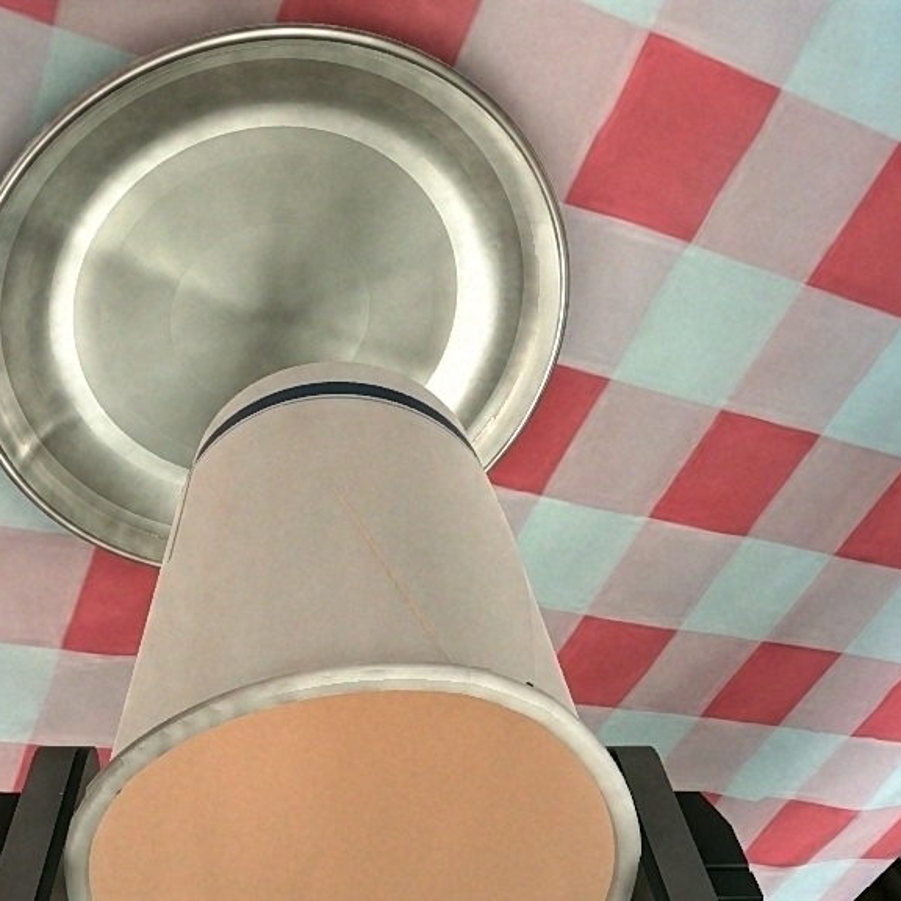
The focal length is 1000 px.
From the tips of the fingers, how far forward along the approach axis is point x=53, y=609?

To be level with point x=53, y=609, the gripper must still advance 12.8 cm.

Give the vertical distance between the gripper's pointing direction and point x=662, y=36 in the hand-mounted camera view.

In the gripper frame, the vertical correction needed to align with point x=662, y=36 is 7.3 cm up.

Lateral offset, tool tip to point x=662, y=36?

The horizontal offset in the image from the tool tip to point x=662, y=36 is 7.3 cm to the right.

Tell me the along-axis distance from the gripper's tips to point x=662, y=36.

The approach-axis offset between the TCP and point x=662, y=36 is 14.7 cm.

Should the TCP slide left or right to align with point x=53, y=609?

To bring the tool in line with point x=53, y=609, nudge it left.

